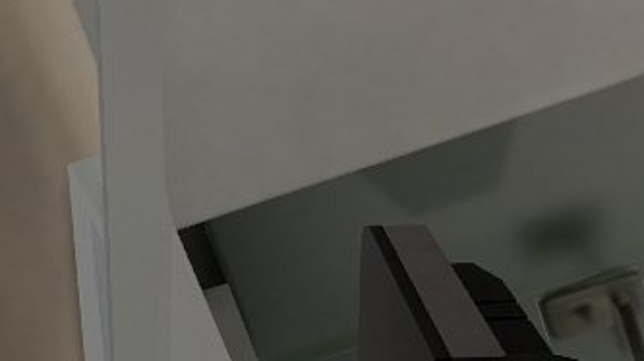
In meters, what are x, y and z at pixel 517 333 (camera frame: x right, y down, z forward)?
(0.019, 0.015, 0.137)

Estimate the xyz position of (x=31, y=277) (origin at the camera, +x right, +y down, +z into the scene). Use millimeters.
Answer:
(-89, 30, 401)

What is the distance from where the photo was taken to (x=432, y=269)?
14.2cm

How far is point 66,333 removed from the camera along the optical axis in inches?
16.50

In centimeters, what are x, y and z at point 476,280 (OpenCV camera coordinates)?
(1.7, 1.1, 14.9)

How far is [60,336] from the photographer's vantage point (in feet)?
1.349

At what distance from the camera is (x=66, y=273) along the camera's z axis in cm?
44.2

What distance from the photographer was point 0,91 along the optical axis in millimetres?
432

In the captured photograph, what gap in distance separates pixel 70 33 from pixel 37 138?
124 mm

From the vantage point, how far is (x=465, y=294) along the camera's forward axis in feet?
0.446

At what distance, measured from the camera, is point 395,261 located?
0.143 m

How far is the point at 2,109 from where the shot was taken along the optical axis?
0.428 metres

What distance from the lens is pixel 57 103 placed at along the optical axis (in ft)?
1.661
